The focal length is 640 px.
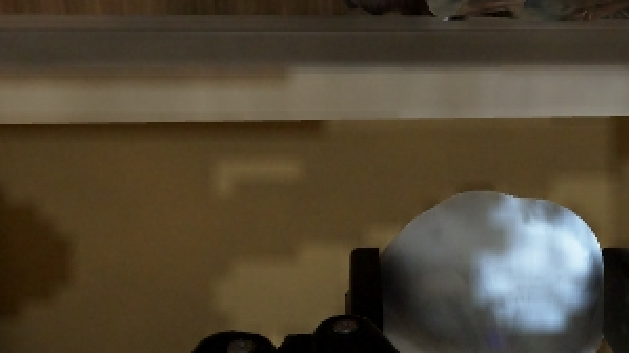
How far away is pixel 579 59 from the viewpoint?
140 millimetres

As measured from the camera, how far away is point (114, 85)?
0.141 meters

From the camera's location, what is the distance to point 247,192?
0.258 m

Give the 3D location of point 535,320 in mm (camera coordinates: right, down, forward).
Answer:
(50, 33, 138)

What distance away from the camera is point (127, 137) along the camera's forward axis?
0.253m

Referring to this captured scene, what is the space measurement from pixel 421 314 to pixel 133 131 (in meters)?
0.150

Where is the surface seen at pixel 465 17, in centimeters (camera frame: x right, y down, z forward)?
(4.7, -4.9, 19.2)

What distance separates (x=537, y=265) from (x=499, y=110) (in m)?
0.037

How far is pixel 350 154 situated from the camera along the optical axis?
25.3 centimetres

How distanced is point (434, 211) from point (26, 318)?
194mm

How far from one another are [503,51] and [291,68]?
48mm

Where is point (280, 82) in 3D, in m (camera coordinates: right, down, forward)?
(-0.007, -0.020, 0.140)

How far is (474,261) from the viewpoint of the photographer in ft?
0.455

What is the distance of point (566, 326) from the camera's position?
5.54 inches

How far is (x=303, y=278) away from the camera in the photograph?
26.8cm

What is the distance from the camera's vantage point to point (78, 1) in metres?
0.964
